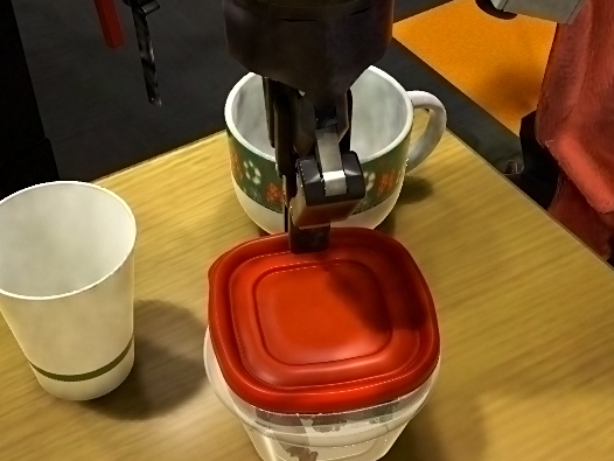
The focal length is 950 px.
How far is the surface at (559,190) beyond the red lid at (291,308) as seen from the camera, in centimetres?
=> ~57.1 centimeters
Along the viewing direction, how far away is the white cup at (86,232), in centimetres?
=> ~54.9 centimeters
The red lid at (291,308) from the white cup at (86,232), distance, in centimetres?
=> ~14.1 centimeters
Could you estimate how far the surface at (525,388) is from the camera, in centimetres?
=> ~56.5 centimeters
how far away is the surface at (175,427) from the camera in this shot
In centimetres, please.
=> ~54.0 centimeters
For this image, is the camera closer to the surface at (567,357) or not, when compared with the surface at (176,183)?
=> yes
